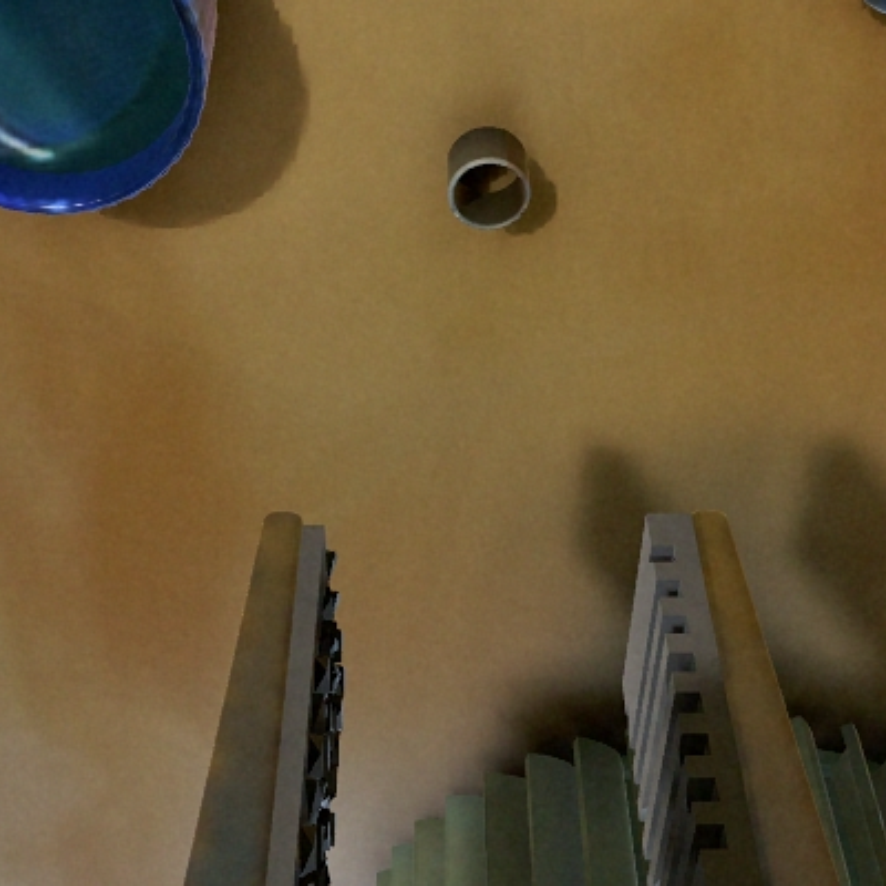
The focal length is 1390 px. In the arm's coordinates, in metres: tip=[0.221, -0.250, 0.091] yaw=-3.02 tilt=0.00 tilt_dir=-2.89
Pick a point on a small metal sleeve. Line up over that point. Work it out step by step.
Small metal sleeve: at (506, 149)
Where the gripper would land: (472, 182)
Offset right in the picture ≈ 0.004 m
Offset up in the picture ≈ 0.009 m
Picture right, in the arm's axes = (cos(yaw), sin(yaw)) = (cos(-3.02), sin(-3.02)) = (-0.993, -0.121)
Picture up, in the arm's axes = (-sin(yaw), cos(yaw)) = (0.121, -0.993)
Move = offset right × picture right + offset up × picture up = 0.004 × (-0.993, -0.121) + 0.009 × (0.121, -0.993) = (-0.003, -0.009) m
Goal = tip + move = (0.221, -0.250) + (-0.003, -0.009) = (0.218, -0.259) m
Distance to move = √((-0.003)² + (-0.009)²) = 0.009 m
Lined up to begin with (within 0.02 m)? 0.009 < 0.02, so yes
